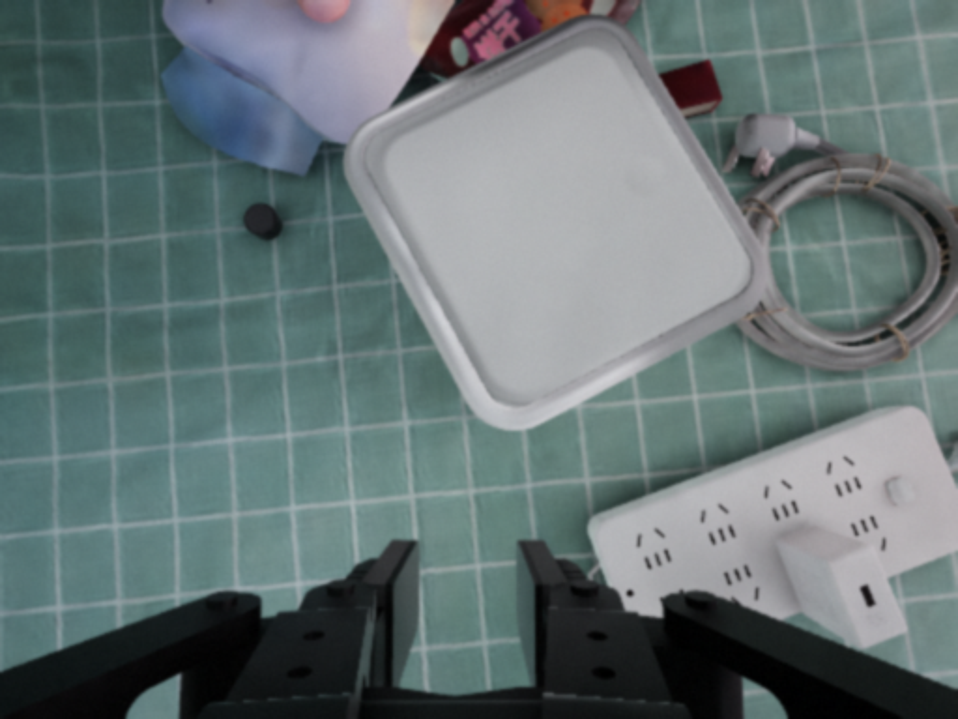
<question>Is the white plug adapter at a distance of less than 41cm from the tips of the gripper fingers? Return a boolean.</question>
<answer>True</answer>
<question>Along the approach direction, how far must the gripper still advance to reach the small black cap?</question>
<answer>20.7cm</answer>
<question>Is the separation between the spot at pixel (762, 201) and the tool tip below 22cm? Return a boolean.</question>
<answer>False</answer>
<question>lateral delta fingertips to the small black cap</question>
<answer>13.5cm to the left</answer>
<question>Tell me which way, left or right, the TCP should go for the spot at pixel (859, 573).</question>
<answer>Right</answer>
<question>does the spot at pixel (371, 551) fall within 10cm of gripper tips
Return a boolean.</question>
<answer>False</answer>
<question>Along the gripper's pointing direction, would the spot at pixel (859, 573) lie beyond a 30cm advance? Return a boolean.</question>
<answer>False</answer>
